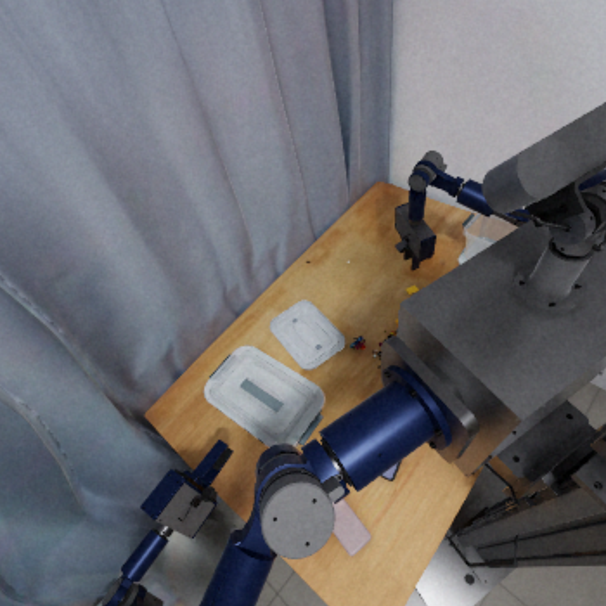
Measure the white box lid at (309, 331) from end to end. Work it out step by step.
True size ≈ 18.0 cm
Endpoints: (287, 350), (327, 317)
Size in pixels = √((327 - 287)² + (350 - 317)²) = 52 px
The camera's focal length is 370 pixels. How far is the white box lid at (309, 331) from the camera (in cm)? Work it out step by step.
Distance = focal length · true size / size in pixels = 370 · 18.0 / 52 = 128.1 cm
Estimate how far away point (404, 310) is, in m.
0.44
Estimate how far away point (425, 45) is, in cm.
113.5
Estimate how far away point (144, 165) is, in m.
0.78
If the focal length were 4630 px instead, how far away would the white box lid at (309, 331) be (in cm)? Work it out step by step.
Distance = focal length · true size / size in pixels = 4630 · 18.0 / 52 = 1602.7 cm
